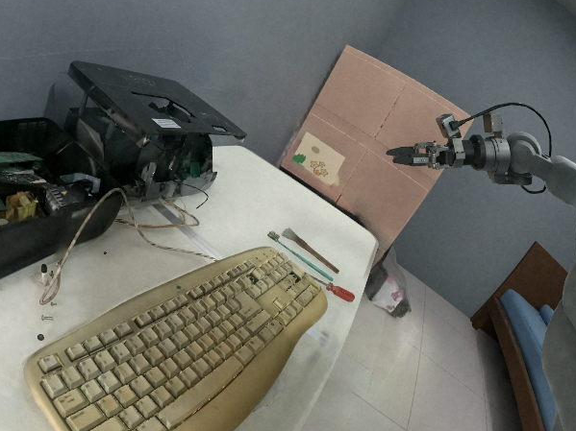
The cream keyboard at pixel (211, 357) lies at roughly 0.294 meters from the camera.
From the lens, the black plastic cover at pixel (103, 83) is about 0.355 meters away.
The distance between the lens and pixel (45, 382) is 0.169 meters.
